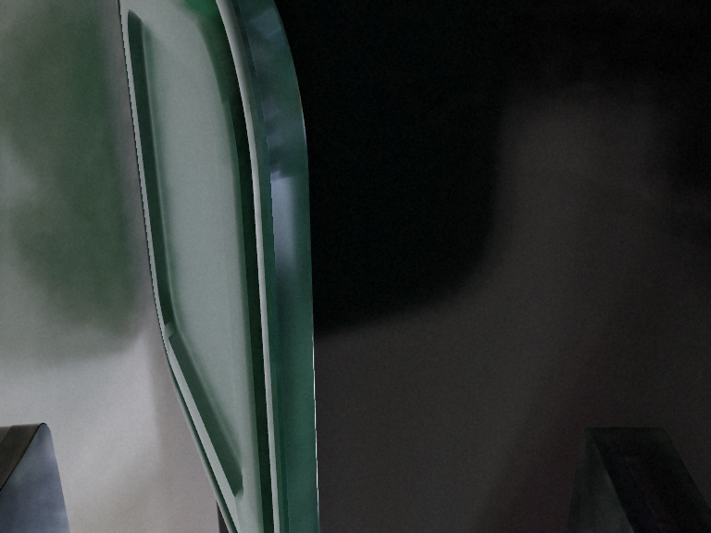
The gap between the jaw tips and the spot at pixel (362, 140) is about 0.070 metres.
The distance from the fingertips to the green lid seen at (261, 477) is 0.024 metres.
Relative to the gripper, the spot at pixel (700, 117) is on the right.
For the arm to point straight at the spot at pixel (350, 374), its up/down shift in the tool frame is 0.032 metres down.
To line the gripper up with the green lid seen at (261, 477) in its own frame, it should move 0.008 metres left and 0.014 metres down.
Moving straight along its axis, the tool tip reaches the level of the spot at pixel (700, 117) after 0.050 metres.
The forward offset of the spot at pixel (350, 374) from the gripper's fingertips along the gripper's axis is 0.069 metres.
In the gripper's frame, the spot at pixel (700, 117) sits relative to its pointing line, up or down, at 0.023 metres up.
